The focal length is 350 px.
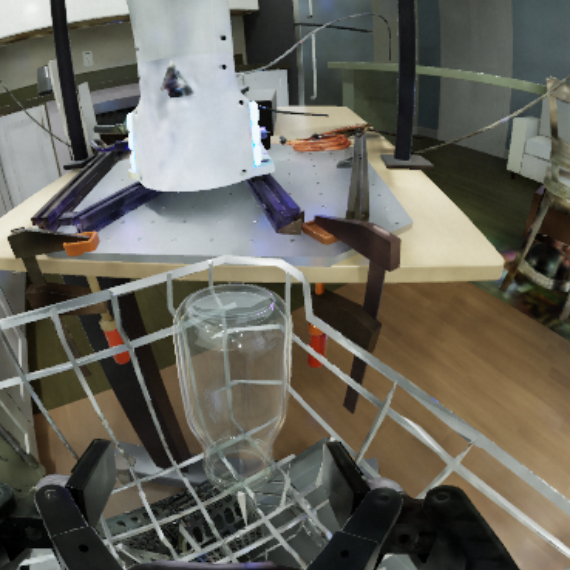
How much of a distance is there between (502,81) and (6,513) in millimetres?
1587

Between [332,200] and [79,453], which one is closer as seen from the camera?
[332,200]

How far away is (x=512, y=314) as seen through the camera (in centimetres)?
130.8

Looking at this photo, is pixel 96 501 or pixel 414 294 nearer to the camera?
pixel 96 501

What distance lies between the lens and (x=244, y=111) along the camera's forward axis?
33.5cm

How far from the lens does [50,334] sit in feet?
3.885

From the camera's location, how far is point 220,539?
228 millimetres

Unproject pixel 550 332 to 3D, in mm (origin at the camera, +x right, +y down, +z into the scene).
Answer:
(1149, 241, 1192)

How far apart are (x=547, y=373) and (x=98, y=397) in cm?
158.5

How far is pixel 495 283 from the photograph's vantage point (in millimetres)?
1492

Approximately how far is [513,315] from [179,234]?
148.4 centimetres

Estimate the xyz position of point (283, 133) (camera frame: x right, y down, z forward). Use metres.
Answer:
(0.004, -0.371, 0.800)

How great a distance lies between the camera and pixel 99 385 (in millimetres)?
1017

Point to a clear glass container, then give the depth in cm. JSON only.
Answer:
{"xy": [234, 332], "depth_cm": 18.5}

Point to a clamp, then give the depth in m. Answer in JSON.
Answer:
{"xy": [42, 244], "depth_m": 0.295}

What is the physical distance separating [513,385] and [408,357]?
414mm

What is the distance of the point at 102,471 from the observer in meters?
0.105

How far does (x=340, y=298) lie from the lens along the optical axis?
0.355 m

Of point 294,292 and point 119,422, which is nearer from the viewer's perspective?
point 119,422
